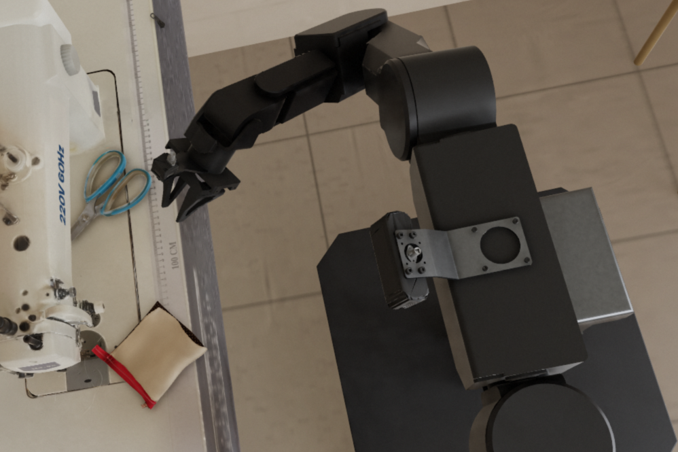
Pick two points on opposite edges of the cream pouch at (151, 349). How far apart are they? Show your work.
Physical size ≈ 11.8 cm
Edges: (122, 378), (181, 322)
Size in pixels = √((181 - 122)² + (378 - 322)²) = 81 px
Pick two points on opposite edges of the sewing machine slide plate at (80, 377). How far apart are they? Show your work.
Physical size ≈ 6.5 cm
Edges: (66, 377), (108, 370)
Size in pixels = √((108 - 66)² + (377 - 370)²) = 43 px
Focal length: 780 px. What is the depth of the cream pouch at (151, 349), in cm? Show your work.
Depth = focal length × physical size / size in pixels = 780 × 11.8 / 81 = 113.6 cm
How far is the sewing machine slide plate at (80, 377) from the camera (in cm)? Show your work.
Depth = focal length × physical size / size in pixels = 780 × 6.5 / 43 = 117.9 cm
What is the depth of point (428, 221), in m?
0.858
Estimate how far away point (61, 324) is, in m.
0.986
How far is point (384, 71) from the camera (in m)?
0.929
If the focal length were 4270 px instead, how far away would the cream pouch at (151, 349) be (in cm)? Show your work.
Depth = focal length × physical size / size in pixels = 4270 × 11.8 / 81 = 622.0 cm
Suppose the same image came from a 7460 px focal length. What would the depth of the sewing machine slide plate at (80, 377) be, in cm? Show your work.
Depth = focal length × physical size / size in pixels = 7460 × 6.5 / 43 = 1127.7 cm
